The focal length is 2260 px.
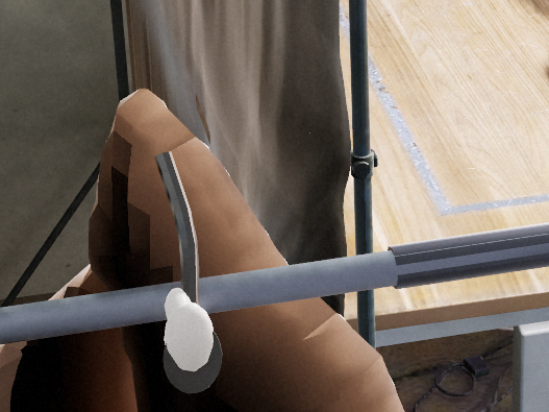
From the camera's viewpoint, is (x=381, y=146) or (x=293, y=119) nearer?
(x=293, y=119)

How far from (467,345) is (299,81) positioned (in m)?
1.667

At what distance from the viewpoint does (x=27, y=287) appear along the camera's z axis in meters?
4.469

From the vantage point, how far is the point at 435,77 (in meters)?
3.360

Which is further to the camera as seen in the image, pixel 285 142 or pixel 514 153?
pixel 514 153

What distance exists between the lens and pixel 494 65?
133.32 inches

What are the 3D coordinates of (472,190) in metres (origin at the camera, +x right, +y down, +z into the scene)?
(0.270, -0.021, 3.079)

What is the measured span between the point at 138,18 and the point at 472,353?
0.912 metres

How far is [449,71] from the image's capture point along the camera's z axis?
3375 millimetres

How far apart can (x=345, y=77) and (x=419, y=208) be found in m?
0.390

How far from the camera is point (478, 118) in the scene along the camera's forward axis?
3.249m

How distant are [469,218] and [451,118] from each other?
0.903ft

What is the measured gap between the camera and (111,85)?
14.046ft

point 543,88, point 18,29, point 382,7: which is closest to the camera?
point 543,88

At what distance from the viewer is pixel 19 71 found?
423.1cm

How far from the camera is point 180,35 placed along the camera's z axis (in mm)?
3426

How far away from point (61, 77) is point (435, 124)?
47.36 inches

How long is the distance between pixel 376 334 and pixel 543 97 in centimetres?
61.0

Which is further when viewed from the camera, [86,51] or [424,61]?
[86,51]

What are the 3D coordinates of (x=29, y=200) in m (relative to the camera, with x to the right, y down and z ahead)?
(-0.474, -0.010, 4.373)

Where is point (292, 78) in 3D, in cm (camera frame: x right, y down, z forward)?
(2.1, -15.3, 271.3)

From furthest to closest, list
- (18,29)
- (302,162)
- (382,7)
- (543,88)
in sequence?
(18,29) → (382,7) → (543,88) → (302,162)

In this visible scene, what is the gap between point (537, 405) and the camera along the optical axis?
293.3cm
